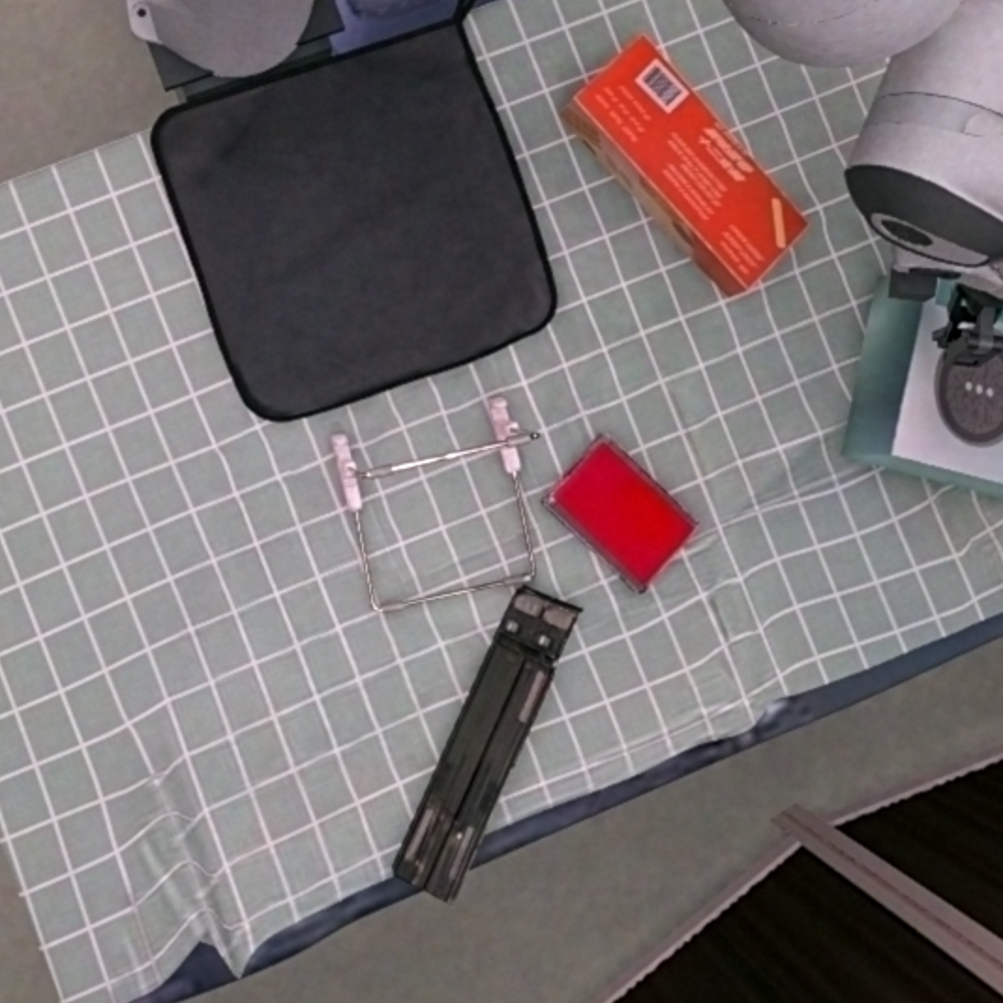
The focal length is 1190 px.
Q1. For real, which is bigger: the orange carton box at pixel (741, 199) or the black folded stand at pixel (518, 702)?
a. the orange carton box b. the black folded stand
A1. b

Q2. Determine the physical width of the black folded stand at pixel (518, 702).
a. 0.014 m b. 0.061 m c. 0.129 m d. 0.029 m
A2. b

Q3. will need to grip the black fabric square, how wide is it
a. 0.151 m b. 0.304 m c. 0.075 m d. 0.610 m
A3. b

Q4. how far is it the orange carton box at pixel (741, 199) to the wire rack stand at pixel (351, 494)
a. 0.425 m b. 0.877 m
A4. a

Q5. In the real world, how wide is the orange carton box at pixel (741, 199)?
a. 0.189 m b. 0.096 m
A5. b

